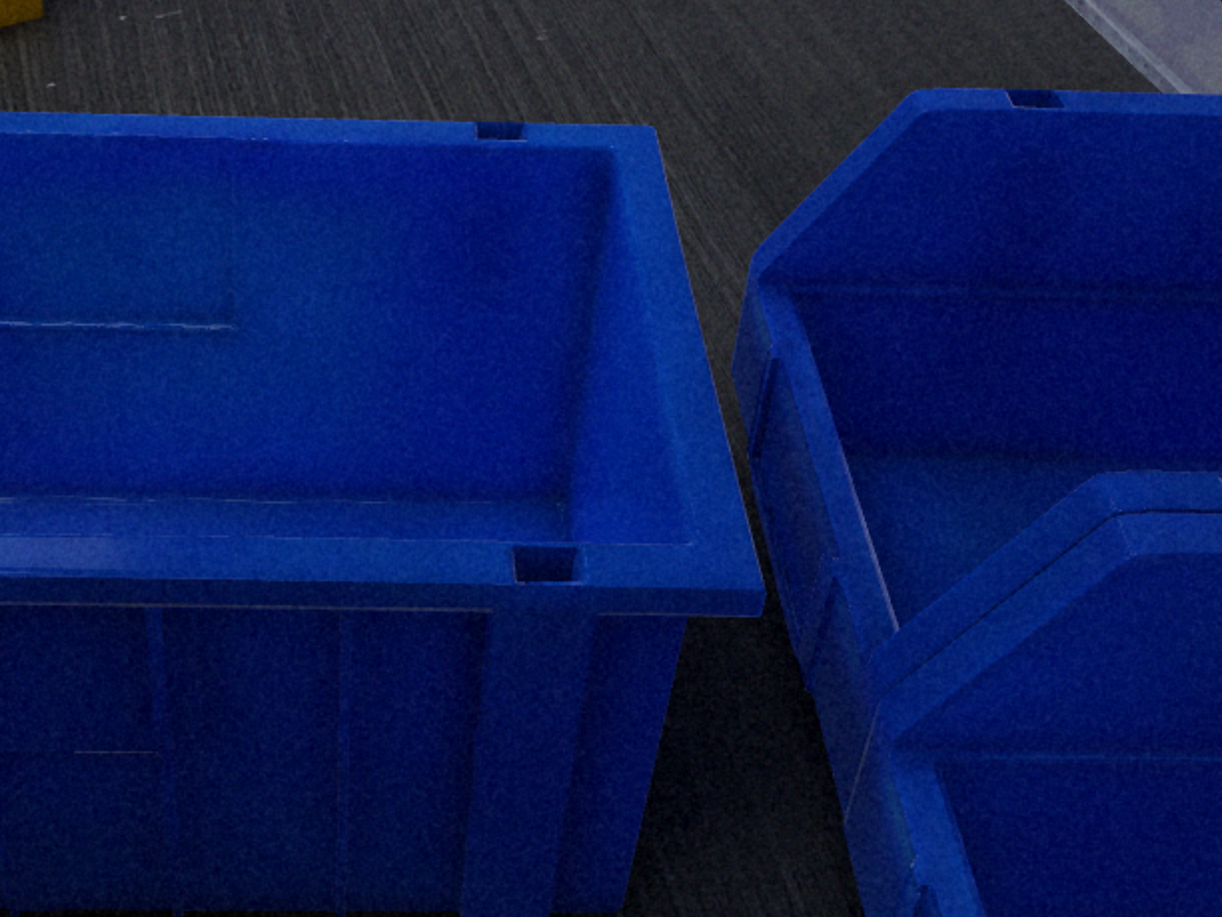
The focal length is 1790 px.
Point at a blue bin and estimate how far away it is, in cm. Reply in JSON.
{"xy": [292, 374], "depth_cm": 45.0}
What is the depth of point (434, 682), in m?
0.33
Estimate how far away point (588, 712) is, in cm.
33.7
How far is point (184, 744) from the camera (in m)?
0.34
